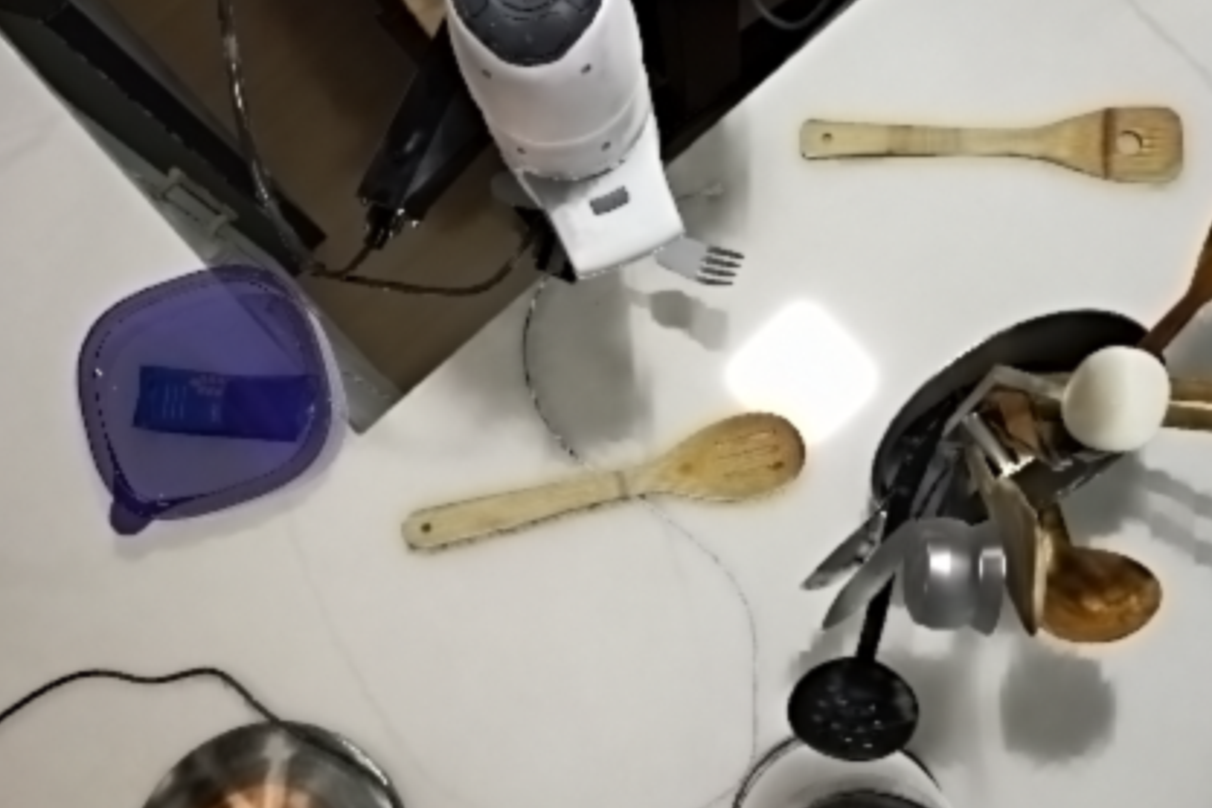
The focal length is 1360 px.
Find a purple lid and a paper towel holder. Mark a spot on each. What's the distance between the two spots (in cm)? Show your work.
Purple lid: pixel (196, 402), depth ≈ 96.5 cm
Paper towel holder: pixel (239, 768), depth ≈ 95.8 cm
Offset in the image plane ≈ 26.0 cm
Depth offset = 96.5 − 95.8 = 0.7 cm
Distance = √(offset in the image plane² + depth offset²) = √(26.0² + 0.7²) = 26.0 cm
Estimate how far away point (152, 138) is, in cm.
146.6
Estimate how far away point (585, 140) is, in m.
0.677
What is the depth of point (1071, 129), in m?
1.042
